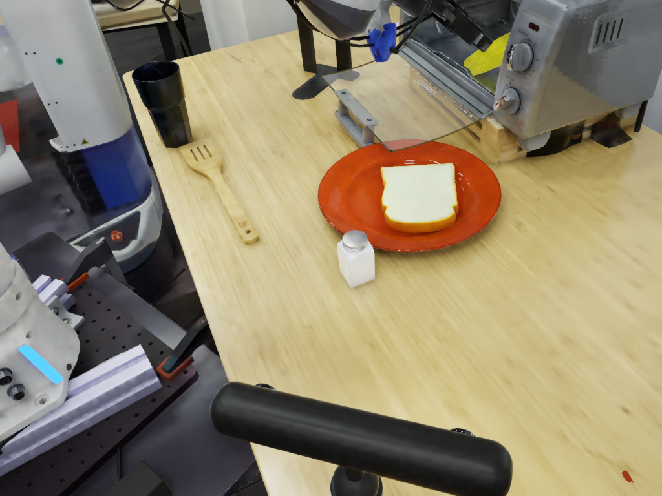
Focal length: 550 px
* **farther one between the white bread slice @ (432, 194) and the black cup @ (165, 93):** the black cup
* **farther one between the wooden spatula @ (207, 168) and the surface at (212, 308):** the wooden spatula @ (207, 168)
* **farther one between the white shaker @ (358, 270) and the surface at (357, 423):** the white shaker @ (358, 270)
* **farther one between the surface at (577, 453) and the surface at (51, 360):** the surface at (51, 360)
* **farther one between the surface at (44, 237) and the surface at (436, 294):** the surface at (44, 237)
